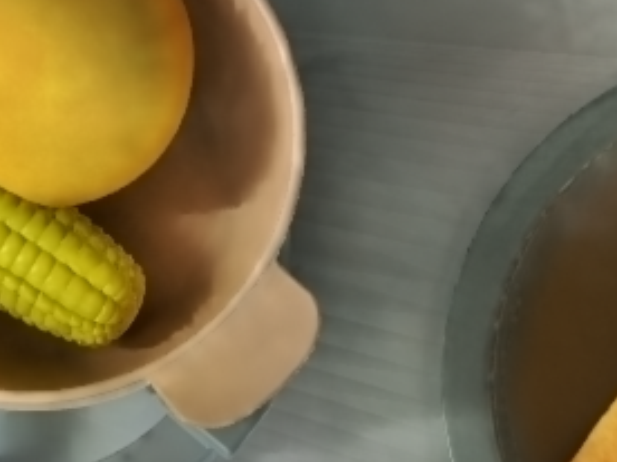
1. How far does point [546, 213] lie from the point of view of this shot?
41.3in.
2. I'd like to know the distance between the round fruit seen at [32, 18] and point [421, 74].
5.2in.
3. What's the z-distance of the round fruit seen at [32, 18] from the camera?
37.7in.
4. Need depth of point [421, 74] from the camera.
41.6in.
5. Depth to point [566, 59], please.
41.7in.
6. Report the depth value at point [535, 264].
41.8in.
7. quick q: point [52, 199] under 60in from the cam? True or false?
True.
